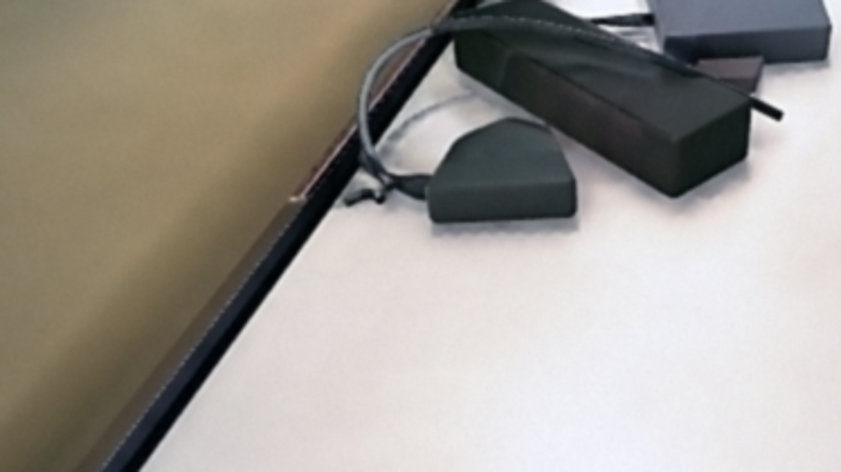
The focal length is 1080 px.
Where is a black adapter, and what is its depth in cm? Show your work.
Position in the image: (498, 167)
Endpoints: (434, 172), (571, 166)
Size in pixels = √((571 - 434)² + (172 - 166)²) = 137 px
Real size ≈ 7.9 cm
Depth = focal length × real size / size in pixels = 1080 × 7.9 / 137 = 62.3 cm
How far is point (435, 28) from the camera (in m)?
0.672
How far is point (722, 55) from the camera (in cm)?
73.9
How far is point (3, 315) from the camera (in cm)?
56.2
